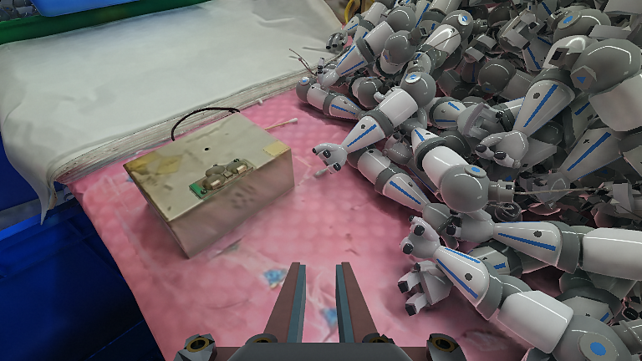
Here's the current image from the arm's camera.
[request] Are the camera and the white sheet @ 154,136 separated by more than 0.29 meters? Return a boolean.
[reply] true
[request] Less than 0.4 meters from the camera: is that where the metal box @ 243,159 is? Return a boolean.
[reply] true
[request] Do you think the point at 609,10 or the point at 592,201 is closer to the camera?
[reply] the point at 609,10
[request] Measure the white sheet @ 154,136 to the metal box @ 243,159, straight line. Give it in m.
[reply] about 0.179 meters
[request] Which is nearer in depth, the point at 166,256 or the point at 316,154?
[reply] the point at 166,256
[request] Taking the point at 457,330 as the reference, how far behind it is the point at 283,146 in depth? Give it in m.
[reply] about 0.065 meters
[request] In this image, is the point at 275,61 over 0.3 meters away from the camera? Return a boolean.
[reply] true
